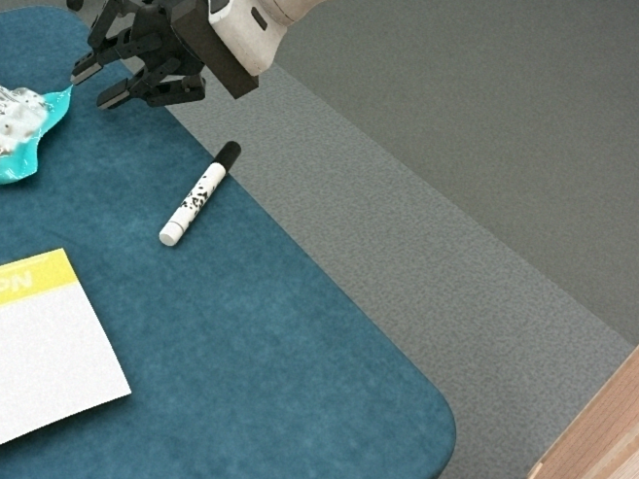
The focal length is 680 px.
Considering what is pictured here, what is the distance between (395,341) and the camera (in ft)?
4.791

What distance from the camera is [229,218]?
62.9 cm

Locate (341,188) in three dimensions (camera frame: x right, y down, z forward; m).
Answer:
(0.058, -0.133, 1.768)

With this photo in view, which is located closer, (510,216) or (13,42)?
(13,42)

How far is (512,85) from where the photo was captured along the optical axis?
2.236 metres

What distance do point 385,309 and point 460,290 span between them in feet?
0.650

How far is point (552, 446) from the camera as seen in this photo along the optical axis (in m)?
1.203

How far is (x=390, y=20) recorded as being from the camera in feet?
7.904

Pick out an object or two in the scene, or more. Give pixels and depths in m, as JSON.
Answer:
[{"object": "white marker", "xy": [172, 230], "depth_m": 0.585}]

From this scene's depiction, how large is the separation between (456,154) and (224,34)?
4.814 feet

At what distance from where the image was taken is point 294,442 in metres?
0.488

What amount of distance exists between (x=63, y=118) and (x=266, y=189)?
1.038 metres

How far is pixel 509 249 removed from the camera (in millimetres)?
1709

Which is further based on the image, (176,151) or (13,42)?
(13,42)

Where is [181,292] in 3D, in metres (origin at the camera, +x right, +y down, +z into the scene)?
(-0.114, 0.044, 0.562)

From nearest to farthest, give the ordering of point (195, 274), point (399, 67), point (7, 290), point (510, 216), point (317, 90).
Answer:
1. point (7, 290)
2. point (195, 274)
3. point (510, 216)
4. point (317, 90)
5. point (399, 67)

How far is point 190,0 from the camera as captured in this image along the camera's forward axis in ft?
1.815

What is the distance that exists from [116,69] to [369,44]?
5.369 feet
